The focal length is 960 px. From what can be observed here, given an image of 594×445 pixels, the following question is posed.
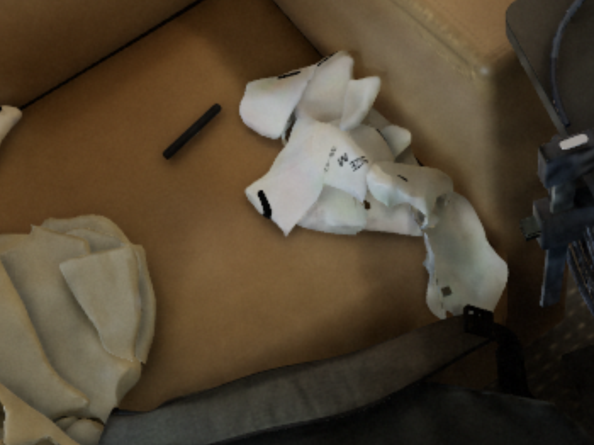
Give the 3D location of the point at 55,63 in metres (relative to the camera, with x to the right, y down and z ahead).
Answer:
(-0.294, -0.192, 1.184)

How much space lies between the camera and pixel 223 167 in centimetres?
106.0

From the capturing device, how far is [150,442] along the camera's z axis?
0.839 metres

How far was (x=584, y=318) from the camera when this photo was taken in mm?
1306

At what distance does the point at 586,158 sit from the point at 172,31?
71.6cm

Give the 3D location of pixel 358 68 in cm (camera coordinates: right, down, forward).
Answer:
(6.7, -16.6, 105.7)

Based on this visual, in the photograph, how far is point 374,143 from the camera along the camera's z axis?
3.184 feet

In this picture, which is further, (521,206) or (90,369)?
(521,206)

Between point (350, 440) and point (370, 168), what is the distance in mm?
268

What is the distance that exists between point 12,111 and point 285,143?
1.140 ft

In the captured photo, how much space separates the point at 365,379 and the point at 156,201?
0.349 meters

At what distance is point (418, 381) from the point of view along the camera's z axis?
0.816m

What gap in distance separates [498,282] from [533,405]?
209 millimetres

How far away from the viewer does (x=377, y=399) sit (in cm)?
80.8

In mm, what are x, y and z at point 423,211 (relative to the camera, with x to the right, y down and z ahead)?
(121, -10, 920)

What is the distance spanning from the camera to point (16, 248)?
970mm

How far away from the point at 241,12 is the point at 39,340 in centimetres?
50.3

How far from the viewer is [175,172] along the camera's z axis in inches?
42.02

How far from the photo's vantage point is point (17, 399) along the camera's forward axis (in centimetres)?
84.2
